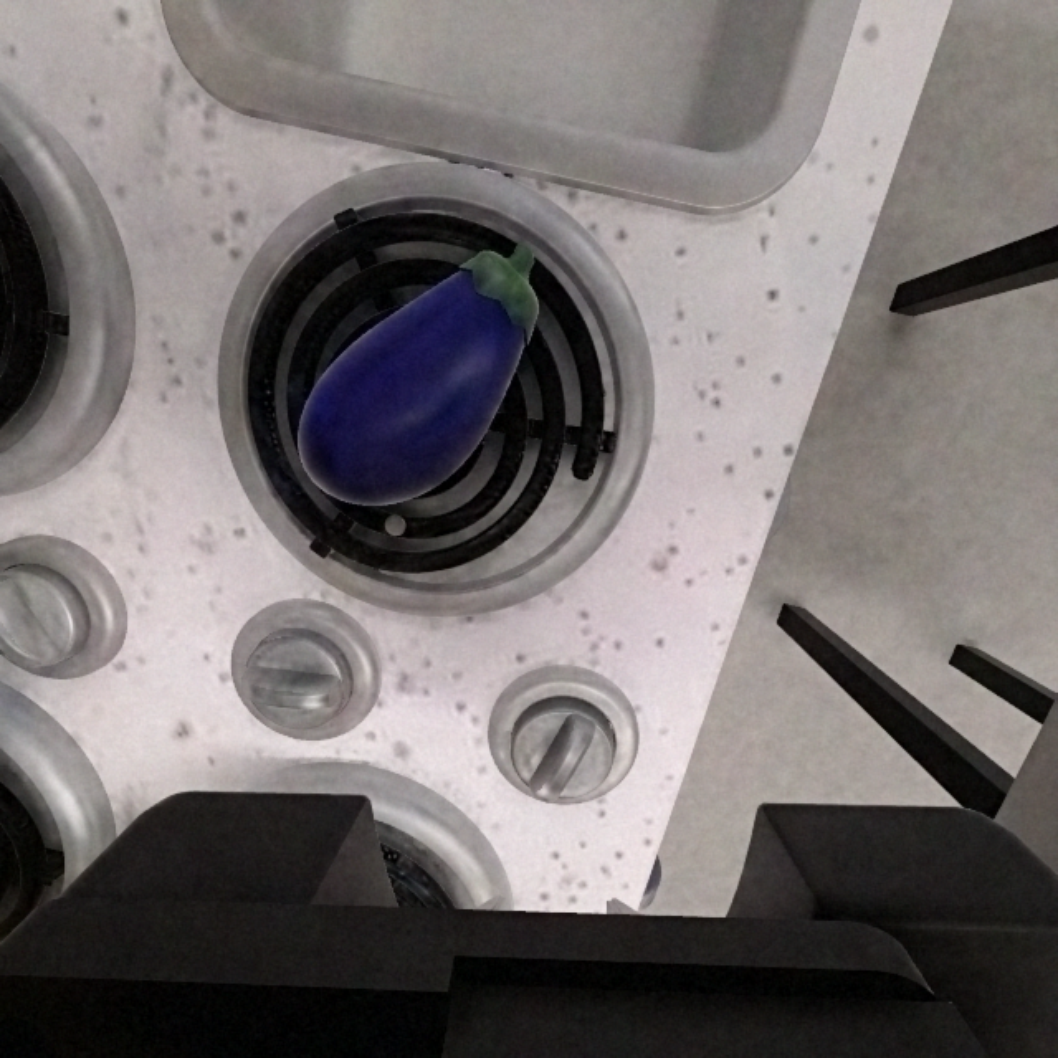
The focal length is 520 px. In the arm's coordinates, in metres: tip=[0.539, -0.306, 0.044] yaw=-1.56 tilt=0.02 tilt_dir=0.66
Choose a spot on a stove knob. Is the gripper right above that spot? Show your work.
Stove knob: pixel (303, 695)
Going straight down, the gripper lands at: (557, 797)
Gap right in the image ≈ -0.083 m
Gap up in the image ≈ 0.036 m
Image right, in the arm's axes = (cos(yaw), sin(yaw)) = (cos(-1.56), sin(-1.56)) = (0.011, -1.000)
Image up, in the arm's axes = (-sin(yaw), cos(yaw)) = (1.000, 0.011)
Move = gap right × image right + gap up × image up = -0.083 × (0.011, -1.000) + 0.036 × (1.000, 0.011) = (0.035, 0.083) m
New position = tip + move = (0.539, -0.306) + (0.035, 0.083) = (0.574, -0.223) m
Length of the move = √(0.035² + 0.083²) = 0.090 m
Lined up (within 0.02 m)? 0.090 ≥ 0.02, so no
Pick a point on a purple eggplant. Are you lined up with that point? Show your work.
Purple eggplant: pixel (410, 369)
Going straight down, the gripper lands at: (557, 797)
Gap right in the image ≈ -0.032 m
Gap up in the image ≈ 0.133 m
Image right, in the arm's axes = (cos(yaw), sin(yaw)) = (cos(-1.56), sin(-1.56)) = (0.011, -1.000)
Image up, in the arm's axes = (-sin(yaw), cos(yaw)) = (1.000, 0.011)
Move = gap right × image right + gap up × image up = -0.032 × (0.011, -1.000) + 0.133 × (1.000, 0.011) = (0.133, 0.033) m
New position = tip + move = (0.539, -0.306) + (0.133, 0.033) = (0.672, -0.273) m
Length of the move = √(0.133² + 0.033²) = 0.137 m
Lined up (within 0.02 m)? 0.137 ≥ 0.02, so no
